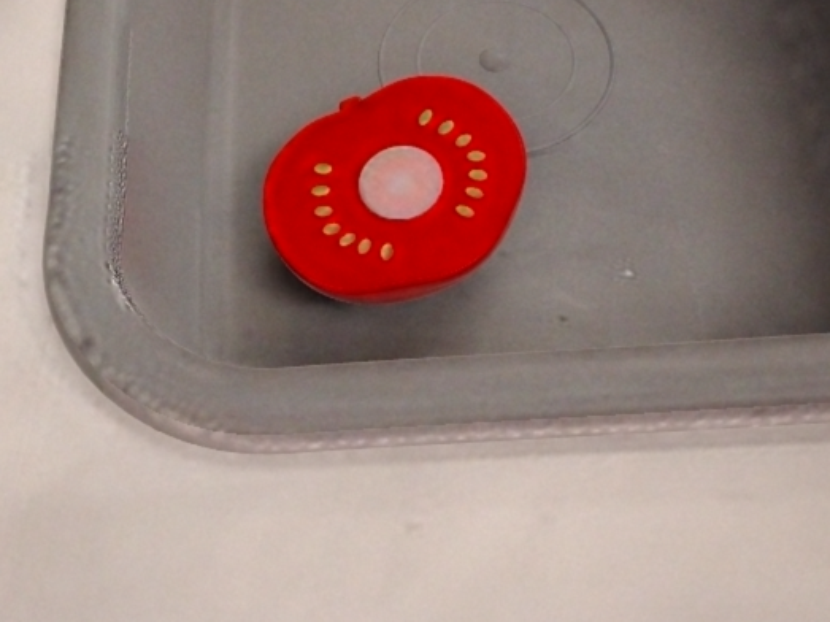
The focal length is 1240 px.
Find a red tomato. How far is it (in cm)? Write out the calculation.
Position in the image: (345, 186)
Edges: (270, 238), (525, 148)
Apparent span = √((525 - 270)² + (238 - 148)²) = 270 px
Real span ≈ 5.6 cm
Distance = focal length · real span / apparent span = 1240 · 5.6 / 270 = 25.7 cm
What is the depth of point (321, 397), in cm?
18.9
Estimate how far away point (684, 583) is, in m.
0.17
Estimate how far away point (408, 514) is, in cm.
18.3
